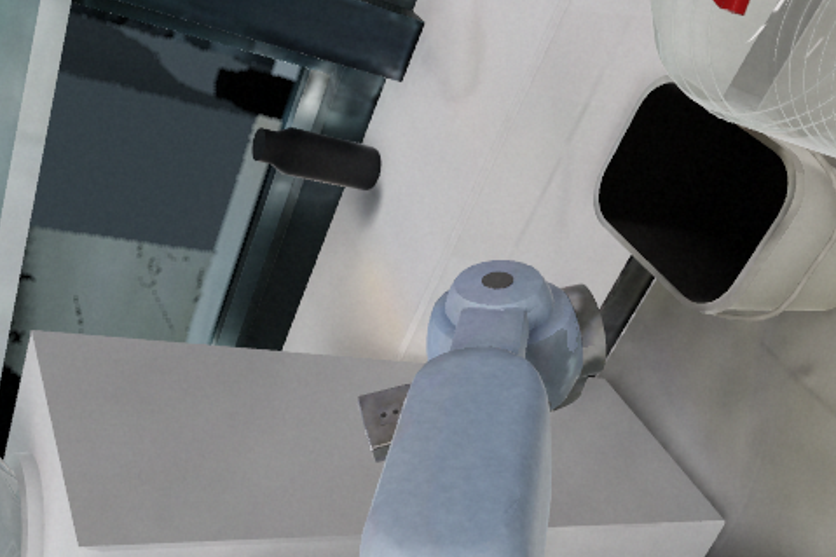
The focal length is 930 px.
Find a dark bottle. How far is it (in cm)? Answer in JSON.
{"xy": [334, 152], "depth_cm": 127.1}
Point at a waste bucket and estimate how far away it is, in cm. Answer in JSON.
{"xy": [676, 196], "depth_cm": 123.5}
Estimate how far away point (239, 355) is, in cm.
108.4
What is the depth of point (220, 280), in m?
1.470
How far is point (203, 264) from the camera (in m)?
1.438
